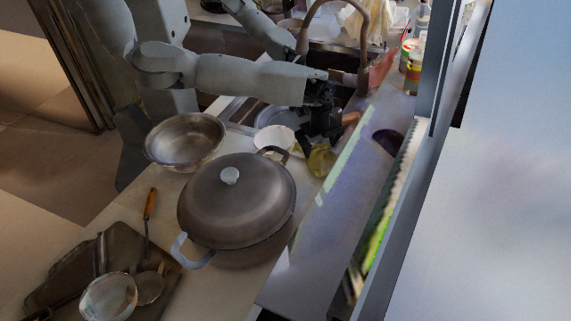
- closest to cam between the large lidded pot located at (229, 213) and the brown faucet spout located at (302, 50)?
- The large lidded pot.
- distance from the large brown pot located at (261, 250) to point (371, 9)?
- 105 centimetres.
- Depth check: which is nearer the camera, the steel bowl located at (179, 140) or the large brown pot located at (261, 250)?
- The large brown pot.
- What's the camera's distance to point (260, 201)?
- 97 centimetres.
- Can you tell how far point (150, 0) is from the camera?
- 136 centimetres.
